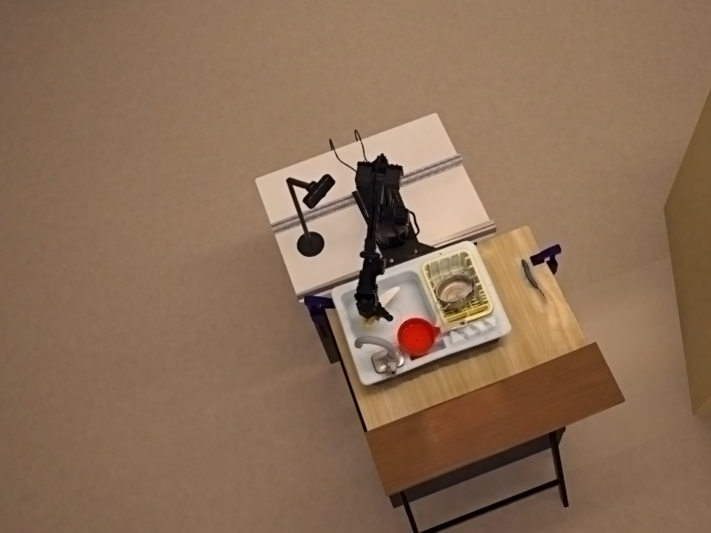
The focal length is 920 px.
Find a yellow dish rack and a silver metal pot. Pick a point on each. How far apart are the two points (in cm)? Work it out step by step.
Yellow dish rack: at (476, 311), depth ≈ 230.1 cm
Silver metal pot: at (463, 289), depth ≈ 231.9 cm
Gap in the image plane ≈ 6.2 cm
Depth gap = 231.9 - 230.1 = 1.8 cm
Distance = √(gap in the image plane² + depth gap²) = √(6.2² + 1.8²) = 6.5 cm
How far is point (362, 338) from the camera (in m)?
2.116
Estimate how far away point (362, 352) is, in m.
2.247
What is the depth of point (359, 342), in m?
2.124
